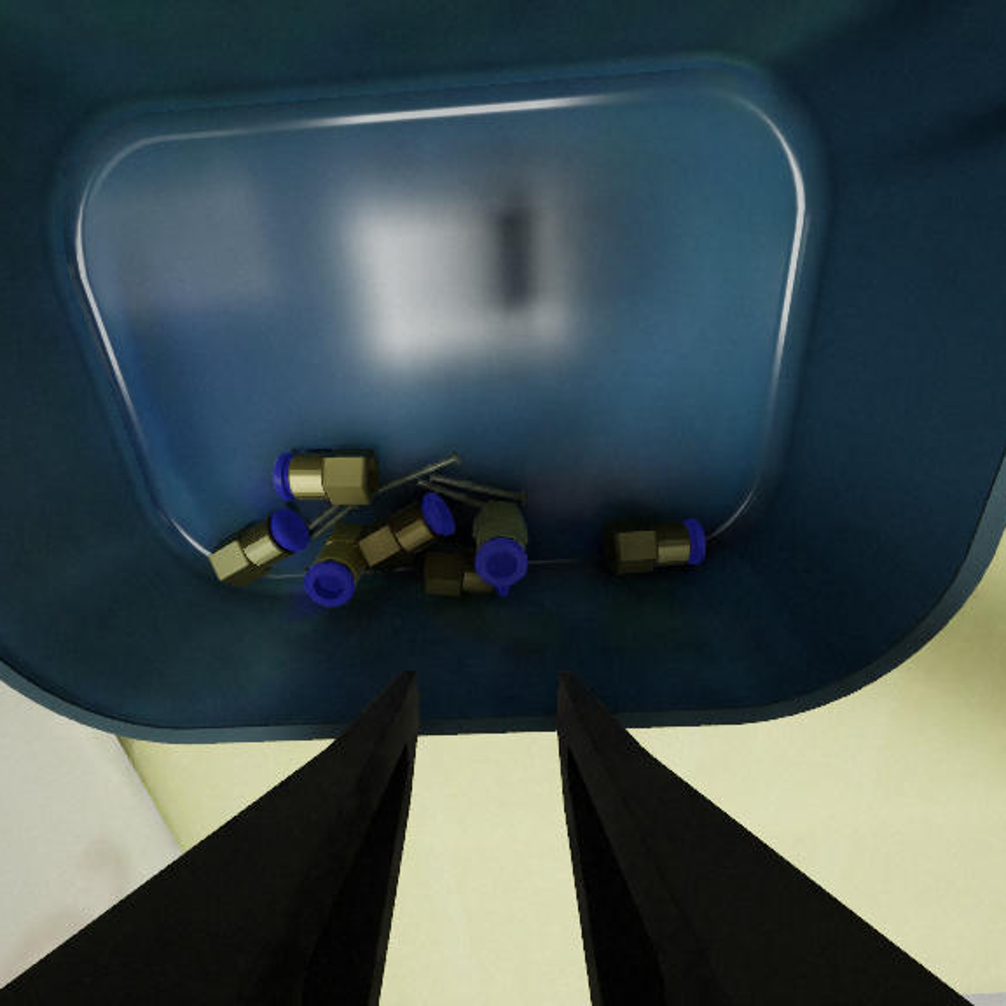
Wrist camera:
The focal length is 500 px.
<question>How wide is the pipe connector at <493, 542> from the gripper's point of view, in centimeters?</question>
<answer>1.5 centimetres</answer>
